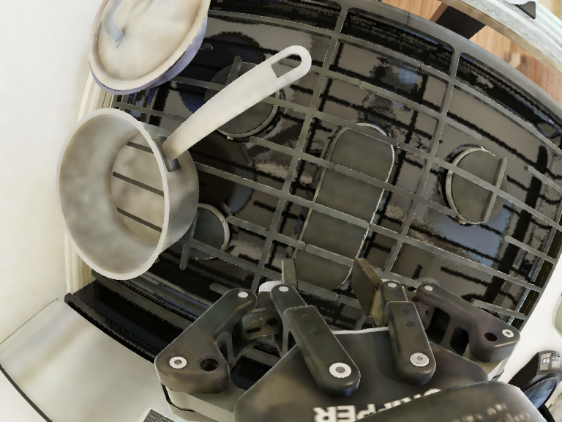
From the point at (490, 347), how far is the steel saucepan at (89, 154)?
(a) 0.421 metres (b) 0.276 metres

a

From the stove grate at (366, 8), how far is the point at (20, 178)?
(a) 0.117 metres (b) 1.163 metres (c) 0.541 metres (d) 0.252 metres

c

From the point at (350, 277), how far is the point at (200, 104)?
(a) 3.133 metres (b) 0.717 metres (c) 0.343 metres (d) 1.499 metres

c

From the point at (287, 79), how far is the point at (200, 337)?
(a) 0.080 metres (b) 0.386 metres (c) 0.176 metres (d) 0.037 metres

c

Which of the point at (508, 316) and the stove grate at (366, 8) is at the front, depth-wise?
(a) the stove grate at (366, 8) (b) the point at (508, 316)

a

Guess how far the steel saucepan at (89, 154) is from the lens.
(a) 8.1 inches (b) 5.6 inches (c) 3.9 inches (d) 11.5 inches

d

